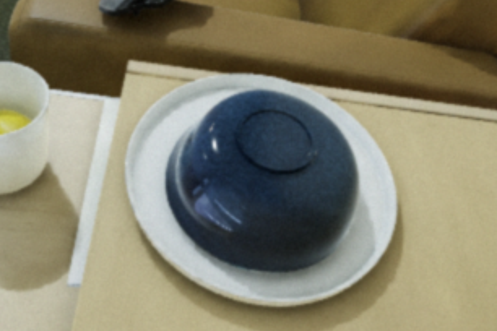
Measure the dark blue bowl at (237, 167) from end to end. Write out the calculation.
Actual size ≈ 16.2 cm
Opposite edges: (201, 120), (332, 251)
Apparent size = √((332 - 201)² + (251 - 120)²) = 185 px
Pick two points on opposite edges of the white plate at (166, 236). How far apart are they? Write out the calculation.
Actual size ≈ 26.3 cm
Opposite edges: (136, 127), (384, 251)
Apparent size = √((384 - 136)² + (251 - 127)²) = 277 px
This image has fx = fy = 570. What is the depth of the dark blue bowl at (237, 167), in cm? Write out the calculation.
Distance = focal length × actual size / apparent size = 570 × 16.2 / 185 = 49.9 cm
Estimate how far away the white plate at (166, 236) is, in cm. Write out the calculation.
Distance = focal length × actual size / apparent size = 570 × 26.3 / 277 = 54.1 cm
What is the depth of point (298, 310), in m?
0.48
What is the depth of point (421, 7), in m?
0.85
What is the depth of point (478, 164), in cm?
63.7
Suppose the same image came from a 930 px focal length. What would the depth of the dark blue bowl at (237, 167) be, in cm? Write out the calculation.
Distance = focal length × actual size / apparent size = 930 × 16.2 / 185 = 81.4 cm
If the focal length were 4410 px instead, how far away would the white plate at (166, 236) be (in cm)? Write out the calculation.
Distance = focal length × actual size / apparent size = 4410 × 26.3 / 277 = 418.7 cm
